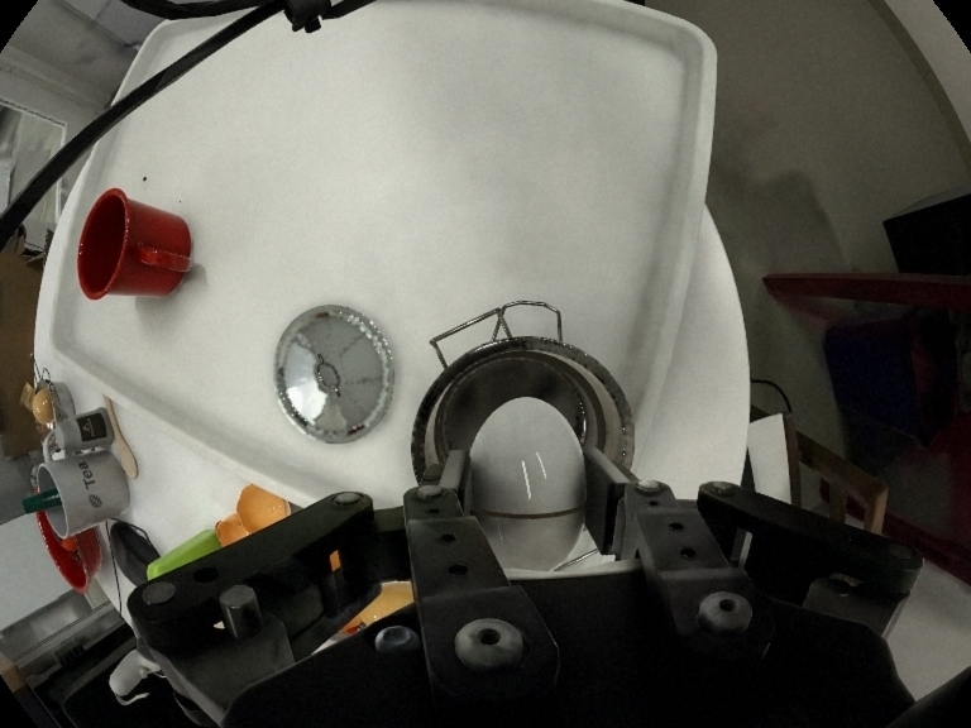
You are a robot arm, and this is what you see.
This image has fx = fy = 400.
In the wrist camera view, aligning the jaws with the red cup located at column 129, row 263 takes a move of 28cm left and 11cm up.
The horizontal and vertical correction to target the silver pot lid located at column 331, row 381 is 12cm left and 1cm up.
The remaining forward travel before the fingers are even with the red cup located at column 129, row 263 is 9cm.
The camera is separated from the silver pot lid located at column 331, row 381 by 27cm.
